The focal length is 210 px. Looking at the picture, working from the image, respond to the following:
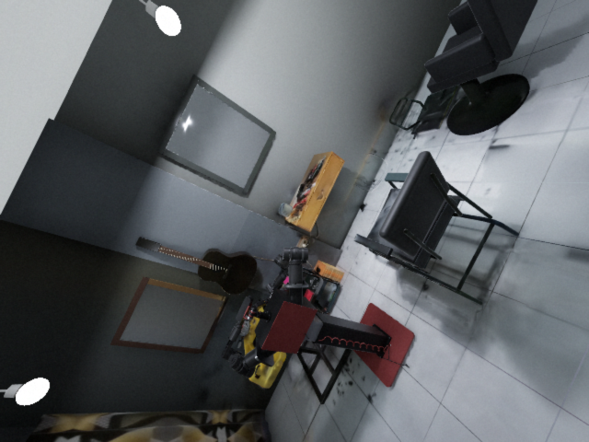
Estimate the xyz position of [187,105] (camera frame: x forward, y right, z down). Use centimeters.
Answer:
(170.2, -87.5, -94.3)

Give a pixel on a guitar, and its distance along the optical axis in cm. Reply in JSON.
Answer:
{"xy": [226, 273], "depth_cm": 197.2}

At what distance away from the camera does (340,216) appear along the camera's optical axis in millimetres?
2627

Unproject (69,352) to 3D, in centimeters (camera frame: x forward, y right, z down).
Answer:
(168.5, -181.8, 106.0)

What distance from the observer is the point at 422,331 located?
5.276 ft

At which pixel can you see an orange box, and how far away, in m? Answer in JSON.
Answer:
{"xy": [327, 269], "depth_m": 2.380}

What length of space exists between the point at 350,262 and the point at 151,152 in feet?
7.415

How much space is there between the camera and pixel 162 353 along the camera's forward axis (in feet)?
6.518

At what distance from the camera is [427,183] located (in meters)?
0.983

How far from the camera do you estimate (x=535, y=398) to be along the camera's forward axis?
1.083 m

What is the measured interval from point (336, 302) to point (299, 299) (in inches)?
50.47

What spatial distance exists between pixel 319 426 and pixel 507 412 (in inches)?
60.76

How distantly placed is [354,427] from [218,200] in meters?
2.261

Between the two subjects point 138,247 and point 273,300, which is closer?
point 273,300

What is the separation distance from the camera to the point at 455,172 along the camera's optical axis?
1.897 metres

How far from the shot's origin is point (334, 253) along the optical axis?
2.621 m

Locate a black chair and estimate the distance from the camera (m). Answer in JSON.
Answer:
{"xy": [404, 226], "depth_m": 0.981}

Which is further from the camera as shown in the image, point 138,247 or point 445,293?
point 138,247

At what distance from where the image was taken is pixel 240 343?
2089 mm

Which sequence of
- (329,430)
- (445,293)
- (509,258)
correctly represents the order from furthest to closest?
(329,430), (445,293), (509,258)
